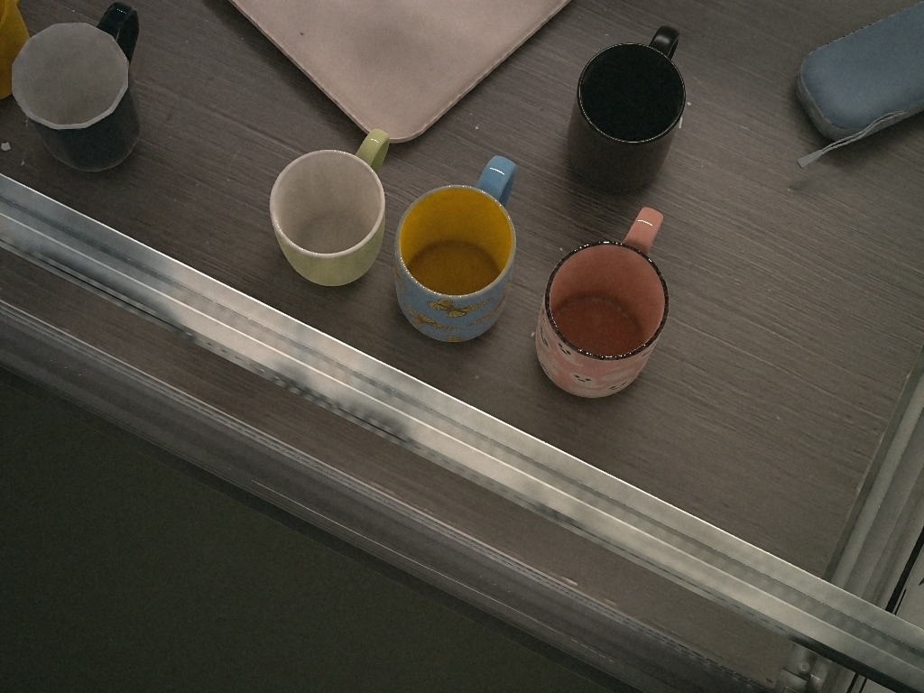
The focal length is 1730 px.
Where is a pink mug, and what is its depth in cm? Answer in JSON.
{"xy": [614, 304], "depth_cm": 131.7}
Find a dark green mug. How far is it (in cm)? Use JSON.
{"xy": [88, 82], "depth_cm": 133.9}
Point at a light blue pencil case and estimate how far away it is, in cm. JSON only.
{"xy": [839, 97], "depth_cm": 133.8}
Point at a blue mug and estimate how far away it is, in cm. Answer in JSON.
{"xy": [443, 254], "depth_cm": 132.8}
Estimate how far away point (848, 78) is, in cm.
134.2
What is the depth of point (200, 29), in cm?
138.5
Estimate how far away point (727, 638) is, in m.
1.259
